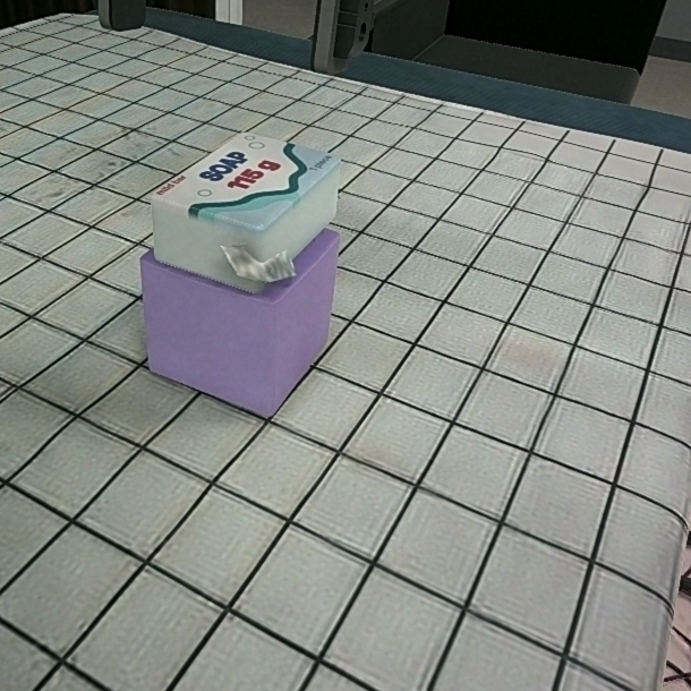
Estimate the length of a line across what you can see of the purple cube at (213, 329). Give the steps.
True size ≈ 9.3 cm
Endpoints: (146, 336), (330, 319)
Size in pixels = √((330 − 146)² + (336 − 319)²) = 185 px
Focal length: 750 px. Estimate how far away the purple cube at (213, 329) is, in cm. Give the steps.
Distance = focal length × true size ÷ size in pixels = 750 × 9.3 ÷ 185 = 37.7 cm
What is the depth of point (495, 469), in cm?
33.3
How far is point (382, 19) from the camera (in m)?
1.369
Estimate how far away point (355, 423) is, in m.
0.353
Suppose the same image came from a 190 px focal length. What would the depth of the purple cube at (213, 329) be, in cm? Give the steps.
Distance = focal length × true size ÷ size in pixels = 190 × 9.3 ÷ 185 = 9.6 cm
